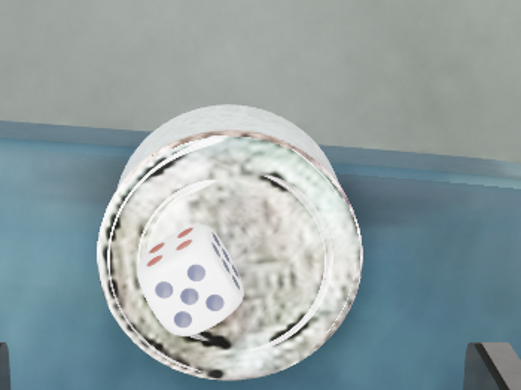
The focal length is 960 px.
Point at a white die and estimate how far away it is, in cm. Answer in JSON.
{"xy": [195, 270], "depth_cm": 19.6}
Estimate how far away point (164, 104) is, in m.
0.978
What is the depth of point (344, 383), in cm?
26.0
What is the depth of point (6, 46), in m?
0.962
